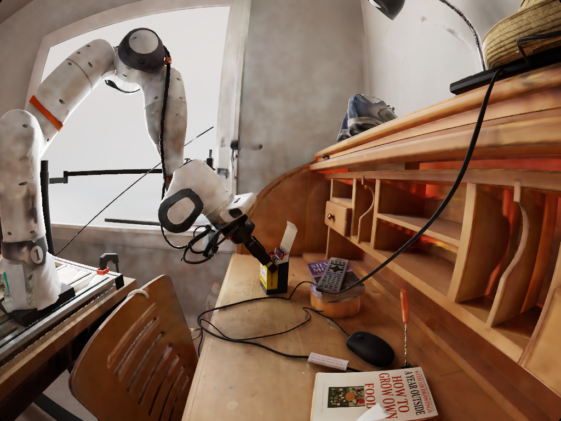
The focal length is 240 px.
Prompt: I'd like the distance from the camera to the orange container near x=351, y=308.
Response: 49.8 cm from the camera.

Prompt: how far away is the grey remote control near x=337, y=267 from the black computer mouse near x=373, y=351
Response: ~26.4 cm

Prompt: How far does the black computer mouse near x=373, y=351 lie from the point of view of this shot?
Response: Depth: 34.6 cm.

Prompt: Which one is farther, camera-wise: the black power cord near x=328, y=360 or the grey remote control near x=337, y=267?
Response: It would be the grey remote control.

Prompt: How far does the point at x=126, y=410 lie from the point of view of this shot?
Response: Approximately 26.2 cm.

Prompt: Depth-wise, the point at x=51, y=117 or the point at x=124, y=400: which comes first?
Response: I'd say the point at x=124, y=400.

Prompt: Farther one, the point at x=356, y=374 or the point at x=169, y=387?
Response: The point at x=169, y=387 is further away.

